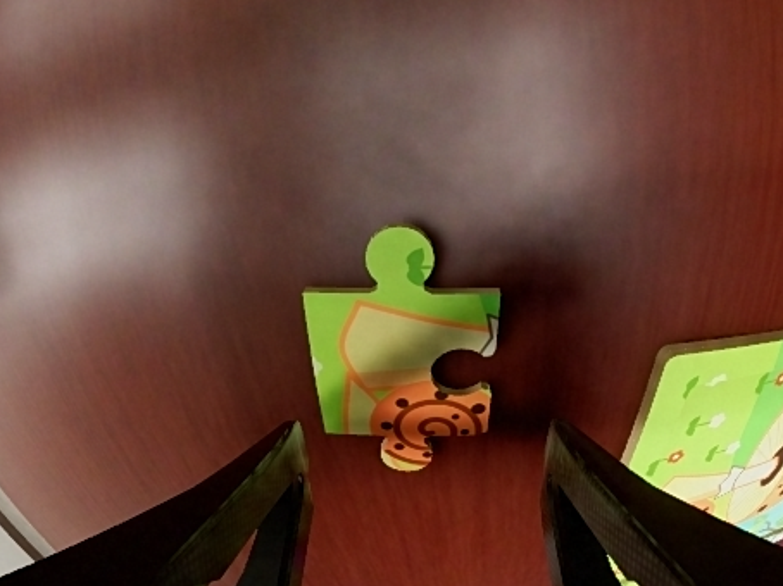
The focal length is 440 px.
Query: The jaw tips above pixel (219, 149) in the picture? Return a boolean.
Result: false
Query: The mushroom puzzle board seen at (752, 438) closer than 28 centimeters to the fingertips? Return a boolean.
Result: true
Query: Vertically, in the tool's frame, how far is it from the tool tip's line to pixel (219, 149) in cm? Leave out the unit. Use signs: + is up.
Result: 6.5
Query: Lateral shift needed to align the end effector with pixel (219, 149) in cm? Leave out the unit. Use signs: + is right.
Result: -3.9
